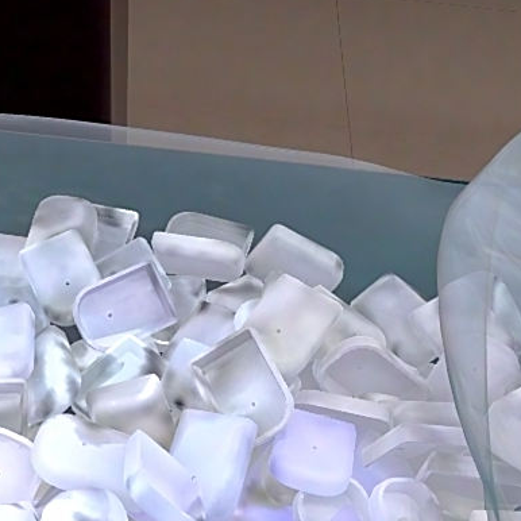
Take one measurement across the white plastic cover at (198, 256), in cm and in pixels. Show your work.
Actual size ≈ 3.1 cm
Edge pixels: (154, 250), (244, 264)
Size in the image = √((244 - 154)² + (264 - 250)²) = 91 px
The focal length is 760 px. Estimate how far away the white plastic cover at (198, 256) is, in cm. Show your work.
Distance = focal length · actual size / size in the image = 760 · 3.1 / 91 = 25.9 cm
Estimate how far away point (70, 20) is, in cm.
58.0
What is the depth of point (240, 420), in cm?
20.6
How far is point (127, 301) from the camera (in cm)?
25.1
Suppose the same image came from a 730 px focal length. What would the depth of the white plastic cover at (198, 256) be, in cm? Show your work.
Distance = focal length · actual size / size in the image = 730 · 3.1 / 91 = 24.9 cm
